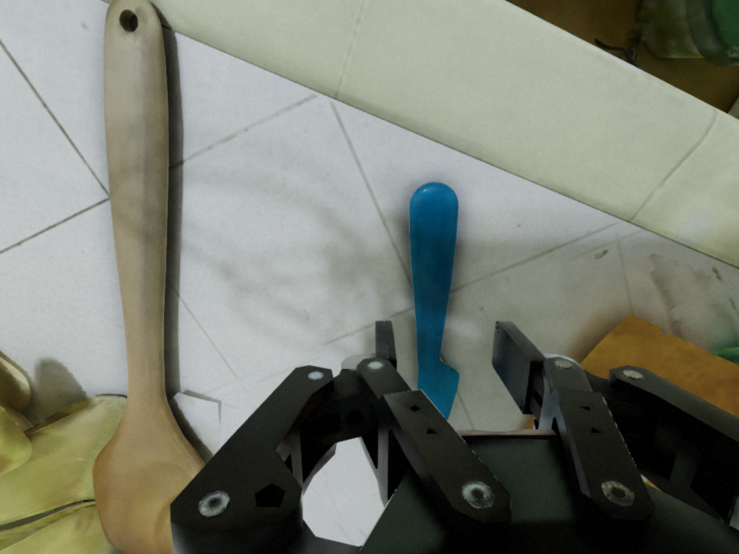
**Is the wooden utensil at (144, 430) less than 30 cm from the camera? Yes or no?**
yes

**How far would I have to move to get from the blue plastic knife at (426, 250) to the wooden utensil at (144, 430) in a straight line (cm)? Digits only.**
17.5

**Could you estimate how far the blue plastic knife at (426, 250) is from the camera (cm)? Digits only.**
18.3

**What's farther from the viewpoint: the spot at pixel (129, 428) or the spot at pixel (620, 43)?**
spot at pixel (620, 43)

